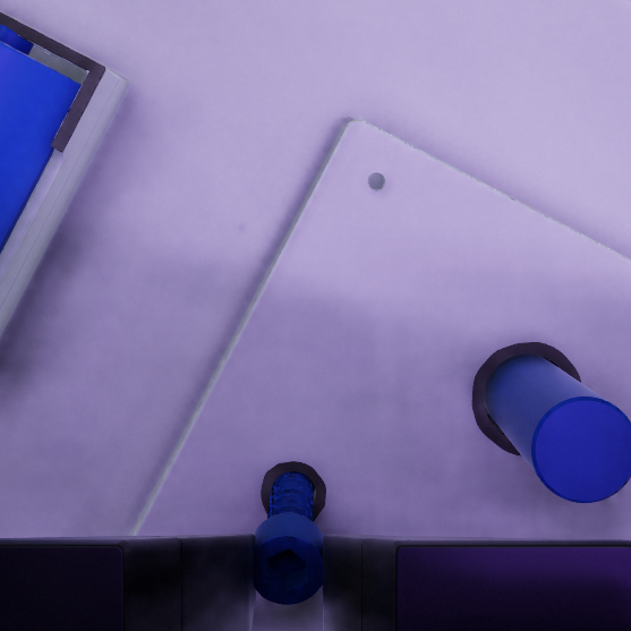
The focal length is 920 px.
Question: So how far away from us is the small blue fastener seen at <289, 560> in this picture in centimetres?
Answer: 16.3

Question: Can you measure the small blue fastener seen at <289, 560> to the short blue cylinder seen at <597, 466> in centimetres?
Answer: 5.5

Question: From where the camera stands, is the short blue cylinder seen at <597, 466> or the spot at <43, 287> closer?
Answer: short blue cylinder seen at <597, 466>

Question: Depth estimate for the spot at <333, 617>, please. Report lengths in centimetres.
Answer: 13.8

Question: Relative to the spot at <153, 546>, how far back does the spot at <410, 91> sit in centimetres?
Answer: 8.3

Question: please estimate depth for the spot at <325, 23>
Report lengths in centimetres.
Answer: 18.3

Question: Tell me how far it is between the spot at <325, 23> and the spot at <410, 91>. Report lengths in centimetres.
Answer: 2.2

